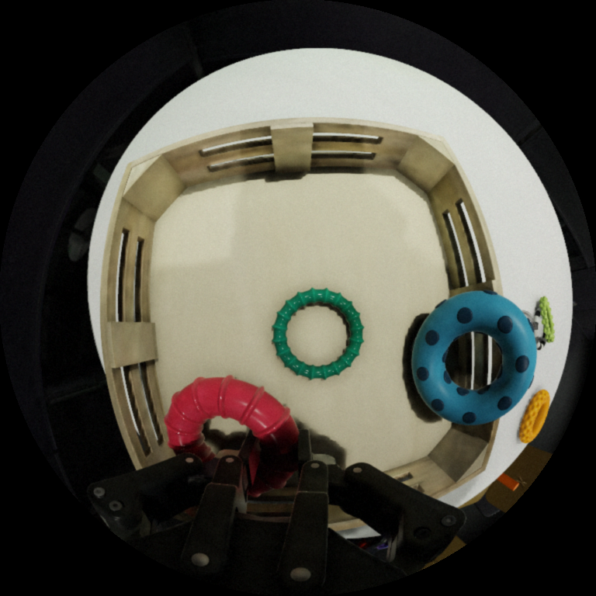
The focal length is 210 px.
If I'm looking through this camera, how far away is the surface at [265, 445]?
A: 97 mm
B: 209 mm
A: 97 mm
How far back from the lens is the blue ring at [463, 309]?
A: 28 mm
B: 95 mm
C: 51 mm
B: 95 mm
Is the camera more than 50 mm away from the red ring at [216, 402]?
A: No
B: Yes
B: Yes
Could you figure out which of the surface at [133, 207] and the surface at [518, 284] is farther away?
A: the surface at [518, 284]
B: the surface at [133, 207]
A: the surface at [518, 284]
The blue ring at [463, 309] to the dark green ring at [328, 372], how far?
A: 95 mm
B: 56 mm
A: 95 mm
